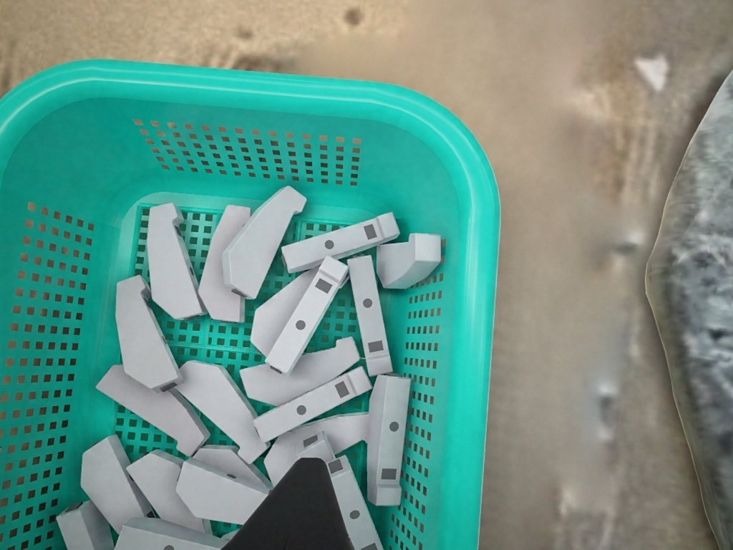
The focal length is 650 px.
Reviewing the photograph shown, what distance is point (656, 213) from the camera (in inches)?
9.54

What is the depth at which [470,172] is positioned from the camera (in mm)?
187

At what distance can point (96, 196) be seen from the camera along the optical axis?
0.756 feet

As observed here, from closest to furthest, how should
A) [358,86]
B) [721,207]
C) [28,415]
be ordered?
[358,86] < [721,207] < [28,415]

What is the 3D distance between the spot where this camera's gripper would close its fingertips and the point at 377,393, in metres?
0.10

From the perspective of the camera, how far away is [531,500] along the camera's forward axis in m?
0.23

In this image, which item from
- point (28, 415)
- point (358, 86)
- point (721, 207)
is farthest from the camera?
point (28, 415)

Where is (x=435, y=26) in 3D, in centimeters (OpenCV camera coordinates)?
(2.7, -9.6, 25.0)

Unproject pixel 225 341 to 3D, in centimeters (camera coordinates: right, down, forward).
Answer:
(-5.1, 2.4, 23.6)

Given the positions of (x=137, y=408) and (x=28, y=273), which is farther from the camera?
(x=137, y=408)

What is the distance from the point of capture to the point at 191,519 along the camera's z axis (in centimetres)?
22.1

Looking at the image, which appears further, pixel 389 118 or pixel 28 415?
pixel 28 415

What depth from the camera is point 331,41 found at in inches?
9.81

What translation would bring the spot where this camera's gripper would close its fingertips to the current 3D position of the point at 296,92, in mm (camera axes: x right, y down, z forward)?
(-11, -91, 76)

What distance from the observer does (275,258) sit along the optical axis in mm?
239

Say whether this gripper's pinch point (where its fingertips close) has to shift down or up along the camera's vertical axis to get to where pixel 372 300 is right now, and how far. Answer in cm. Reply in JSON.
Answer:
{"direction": "up", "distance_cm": 2.8}

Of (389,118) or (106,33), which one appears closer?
(389,118)

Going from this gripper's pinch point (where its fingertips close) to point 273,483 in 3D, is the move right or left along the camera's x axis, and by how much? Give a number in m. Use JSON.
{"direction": "left", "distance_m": 0.022}

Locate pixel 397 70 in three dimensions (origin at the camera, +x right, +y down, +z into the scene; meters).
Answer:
(0.012, -0.078, 0.248)

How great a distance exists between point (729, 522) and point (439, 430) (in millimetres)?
109

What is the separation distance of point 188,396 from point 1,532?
0.07 metres

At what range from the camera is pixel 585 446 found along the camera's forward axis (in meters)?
0.23

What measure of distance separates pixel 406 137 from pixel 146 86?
0.257 feet

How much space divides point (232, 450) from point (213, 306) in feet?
0.17

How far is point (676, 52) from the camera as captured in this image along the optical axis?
0.816 feet

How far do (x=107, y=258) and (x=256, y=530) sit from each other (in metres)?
0.18
